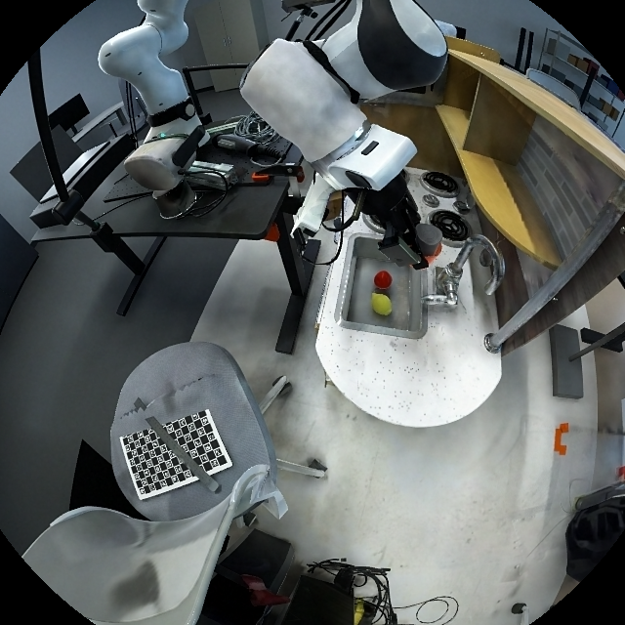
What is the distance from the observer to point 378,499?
0.776 meters

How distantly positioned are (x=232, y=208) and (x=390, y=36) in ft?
1.389

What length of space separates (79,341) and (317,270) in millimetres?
1559

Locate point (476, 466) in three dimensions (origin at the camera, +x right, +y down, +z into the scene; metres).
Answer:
(0.652, 0.613, 0.776)

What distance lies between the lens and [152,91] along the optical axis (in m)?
0.368

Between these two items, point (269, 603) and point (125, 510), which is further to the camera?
point (125, 510)

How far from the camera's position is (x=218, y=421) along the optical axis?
1.754 feet

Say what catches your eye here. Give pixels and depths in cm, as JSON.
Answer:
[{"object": "faucet", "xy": [461, 261], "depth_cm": 41.7}, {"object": "tap lever", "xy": [434, 298], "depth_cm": 47.0}, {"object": "calibration chart", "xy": [163, 473], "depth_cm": 47.4}, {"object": "dark grey strip", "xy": [161, 432], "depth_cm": 52.2}, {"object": "chair", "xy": [176, 552], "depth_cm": 18.4}]

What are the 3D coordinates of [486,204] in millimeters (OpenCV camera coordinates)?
(252, -156, 298)

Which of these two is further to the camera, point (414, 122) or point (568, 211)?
point (414, 122)

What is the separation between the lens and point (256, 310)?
1182mm

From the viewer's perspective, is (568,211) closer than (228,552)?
Yes

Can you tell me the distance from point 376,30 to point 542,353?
1.433 meters

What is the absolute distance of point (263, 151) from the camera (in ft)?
1.714

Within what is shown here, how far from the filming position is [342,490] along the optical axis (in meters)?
0.807

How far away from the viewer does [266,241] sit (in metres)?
1.372

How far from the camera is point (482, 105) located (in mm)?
281

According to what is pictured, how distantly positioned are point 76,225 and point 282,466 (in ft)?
3.488
